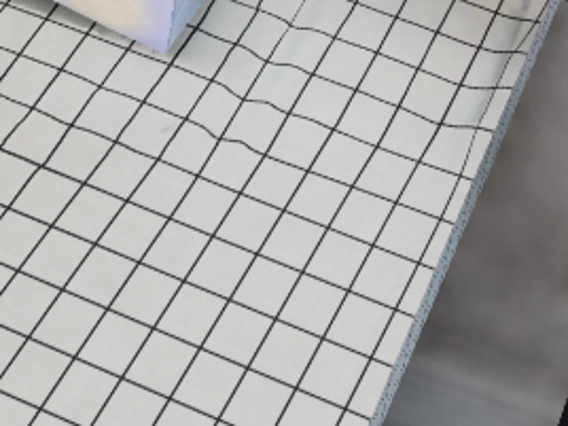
* **the spot at <539, 85> depth from viewpoint:** 1.92 metres
* **depth reading for the spot at <191, 270>:** 1.28 metres
* **the spot at <475, 151> distance from lens:** 1.38 metres
* **the spot at <193, 107> range from camera:** 1.39 metres
* **the spot at <191, 270>–the spot at <539, 85> distance:** 0.76 metres
